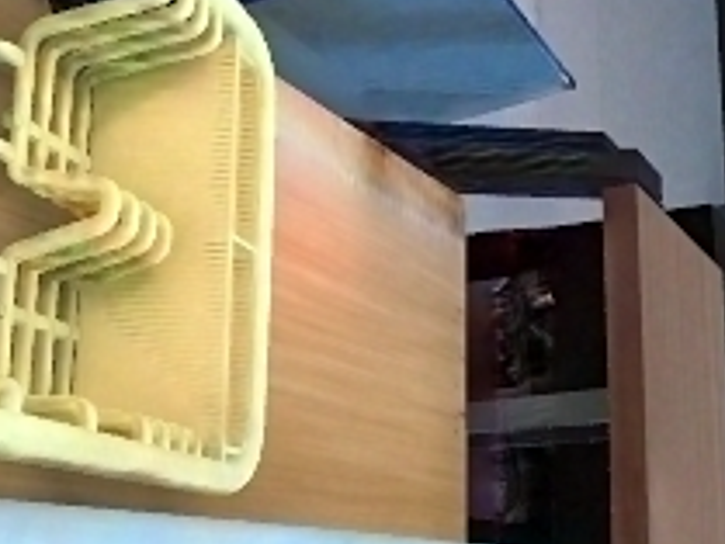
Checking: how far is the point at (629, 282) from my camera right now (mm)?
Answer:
448 millimetres
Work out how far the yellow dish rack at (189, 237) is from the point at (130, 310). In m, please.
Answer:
0.024 metres
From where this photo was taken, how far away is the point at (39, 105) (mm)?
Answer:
263 millimetres
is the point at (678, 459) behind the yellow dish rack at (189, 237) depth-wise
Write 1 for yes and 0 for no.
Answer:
1
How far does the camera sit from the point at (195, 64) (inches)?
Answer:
11.2 inches
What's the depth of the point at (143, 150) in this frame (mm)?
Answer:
280 millimetres
